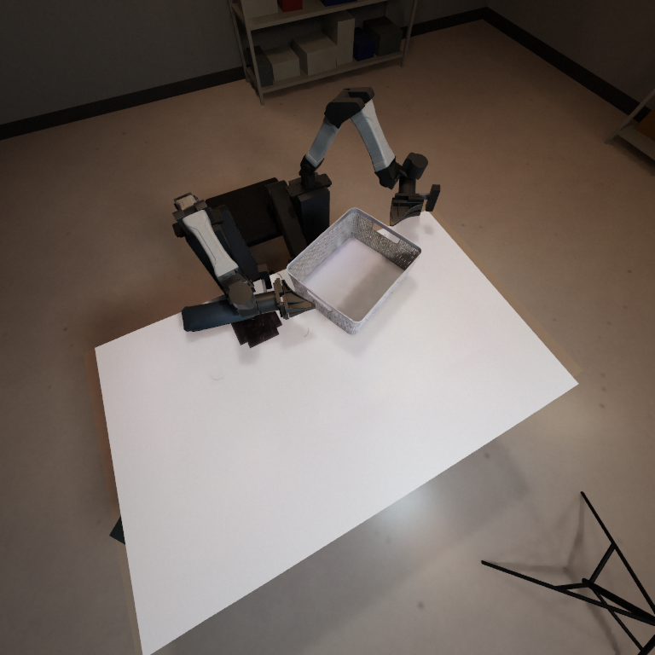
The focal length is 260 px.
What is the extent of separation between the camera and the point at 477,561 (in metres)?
1.202

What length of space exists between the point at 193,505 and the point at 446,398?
0.721m

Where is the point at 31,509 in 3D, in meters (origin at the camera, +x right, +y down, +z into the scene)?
(-1.454, 0.894, 1.282)

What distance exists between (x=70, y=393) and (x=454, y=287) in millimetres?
2064

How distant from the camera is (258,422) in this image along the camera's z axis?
72.3 centimetres

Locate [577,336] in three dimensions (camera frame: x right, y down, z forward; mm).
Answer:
(1560, 56, 1627)

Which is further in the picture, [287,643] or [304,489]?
[287,643]

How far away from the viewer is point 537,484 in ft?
4.334

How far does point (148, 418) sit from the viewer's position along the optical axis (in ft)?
2.386

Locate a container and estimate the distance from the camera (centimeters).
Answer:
[362, 284], 88.5 centimeters

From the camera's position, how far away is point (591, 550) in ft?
3.993

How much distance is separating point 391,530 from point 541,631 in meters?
0.699

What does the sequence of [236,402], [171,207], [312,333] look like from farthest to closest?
[171,207] > [312,333] > [236,402]

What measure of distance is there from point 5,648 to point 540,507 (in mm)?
2443

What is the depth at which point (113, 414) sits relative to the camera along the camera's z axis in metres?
0.732

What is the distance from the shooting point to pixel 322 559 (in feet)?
3.954

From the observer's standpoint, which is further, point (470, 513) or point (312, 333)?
point (470, 513)

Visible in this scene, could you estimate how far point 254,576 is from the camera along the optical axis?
596 mm
